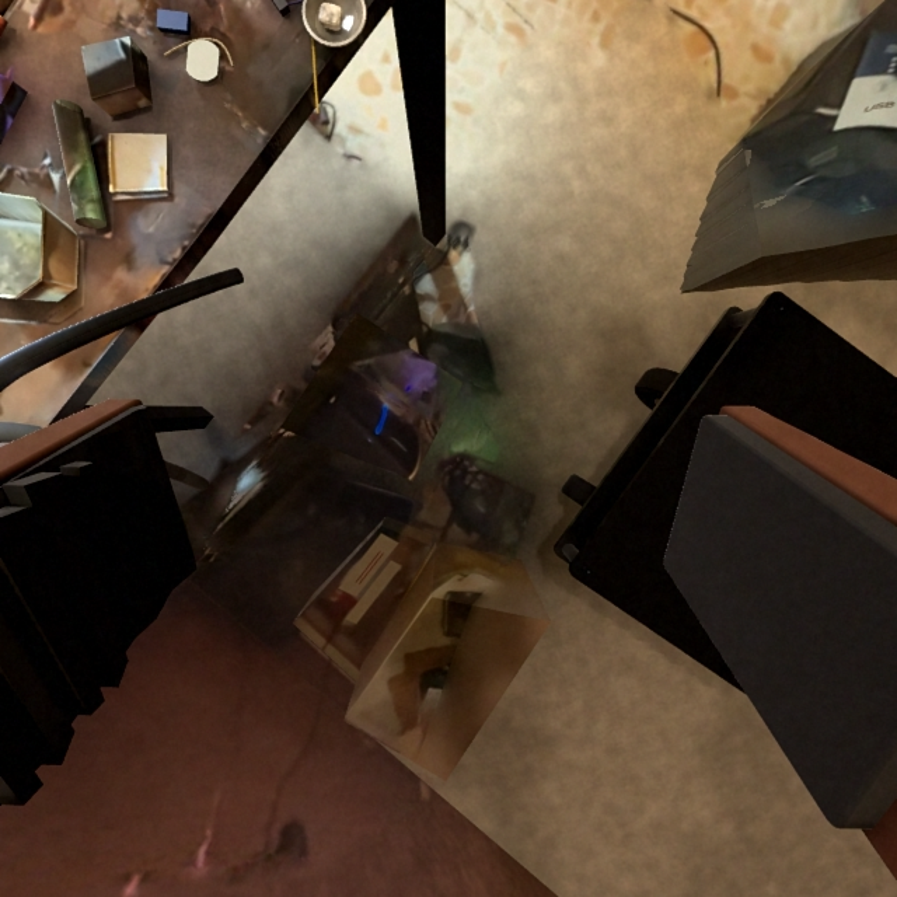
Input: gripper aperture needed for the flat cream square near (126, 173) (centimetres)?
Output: 3.6 centimetres or so.
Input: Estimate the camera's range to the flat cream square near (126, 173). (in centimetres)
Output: It's 28.6 centimetres away.
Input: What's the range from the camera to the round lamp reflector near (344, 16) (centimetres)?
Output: Around 27.9 centimetres.
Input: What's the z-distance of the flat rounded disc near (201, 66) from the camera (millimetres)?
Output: Roughly 280 millimetres.
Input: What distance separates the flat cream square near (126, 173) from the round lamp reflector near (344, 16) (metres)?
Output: I get 0.165 metres.
